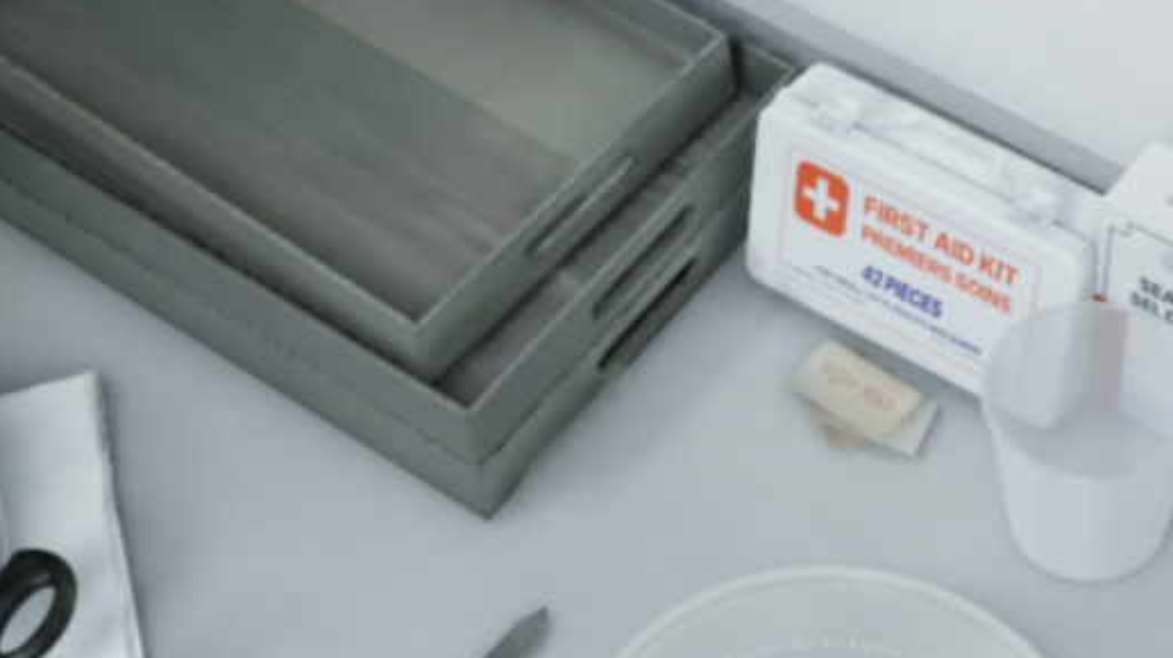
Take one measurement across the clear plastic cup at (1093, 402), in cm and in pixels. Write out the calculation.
Real span ≈ 14.1 cm
Edges: (1029, 557), (1134, 306)
Span in the image = sqrt((1134 - 1029)^2 + (557 - 306)^2) = 272 px
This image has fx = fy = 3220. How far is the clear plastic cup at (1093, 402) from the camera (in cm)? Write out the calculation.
Depth = focal length * real span / span in the image = 3220 * 14.1 / 272 = 166.9 cm
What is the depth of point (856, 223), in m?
1.708
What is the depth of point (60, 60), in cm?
186.2
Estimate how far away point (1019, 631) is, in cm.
164.2
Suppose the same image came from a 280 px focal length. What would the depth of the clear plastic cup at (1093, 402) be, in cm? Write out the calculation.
Depth = focal length * real span / span in the image = 280 * 14.1 / 272 = 14.5 cm
